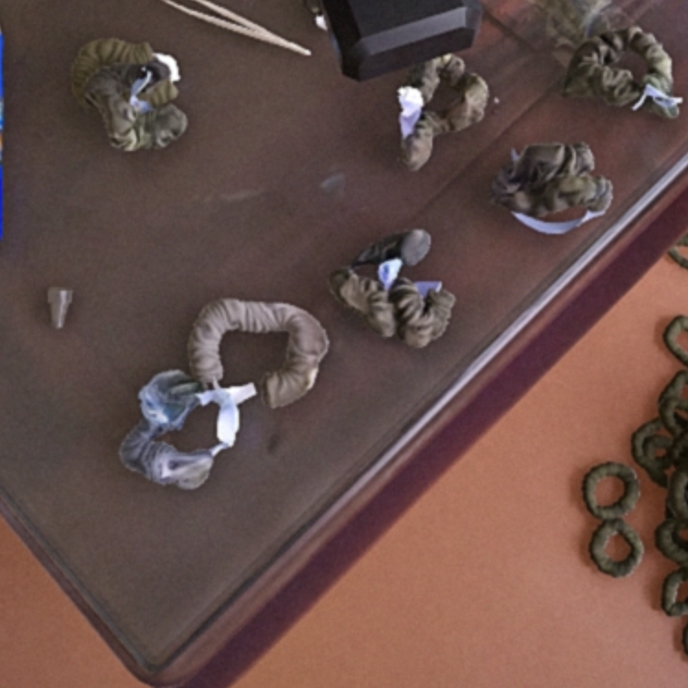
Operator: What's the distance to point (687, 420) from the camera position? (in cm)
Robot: 112.9 centimeters
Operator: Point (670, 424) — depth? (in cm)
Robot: 111.5 centimeters
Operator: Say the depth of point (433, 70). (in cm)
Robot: 55.9 centimeters
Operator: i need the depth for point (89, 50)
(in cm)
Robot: 57.3 centimeters
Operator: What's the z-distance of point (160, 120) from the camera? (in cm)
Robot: 56.6 centimeters
